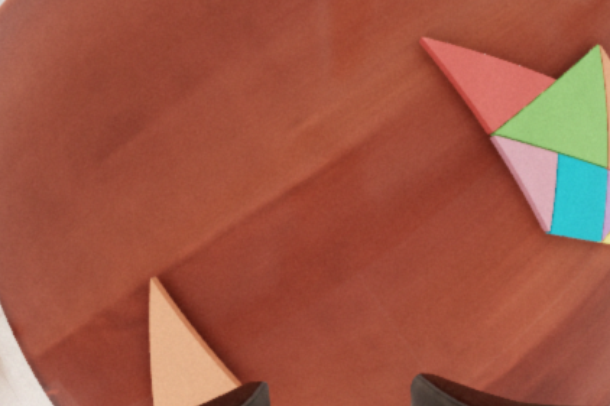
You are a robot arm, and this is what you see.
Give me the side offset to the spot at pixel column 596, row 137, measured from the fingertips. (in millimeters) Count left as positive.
-137
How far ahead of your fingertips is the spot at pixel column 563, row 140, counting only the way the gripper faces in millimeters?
56
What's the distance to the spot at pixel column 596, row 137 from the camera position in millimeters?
123
